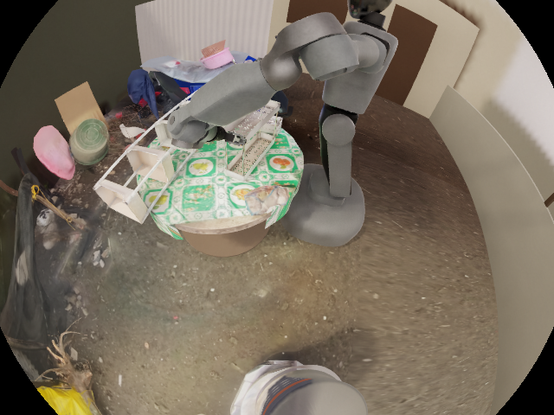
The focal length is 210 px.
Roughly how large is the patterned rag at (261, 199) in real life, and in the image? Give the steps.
Actual size: about 19.9 cm
Opposite edges: (245, 206), (288, 189)
Size in the image = sqrt((288 - 245)^2 + (206 - 189)^2) = 46 px
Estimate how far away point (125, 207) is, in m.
0.725
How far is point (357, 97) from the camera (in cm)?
69.5
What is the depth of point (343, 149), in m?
0.898
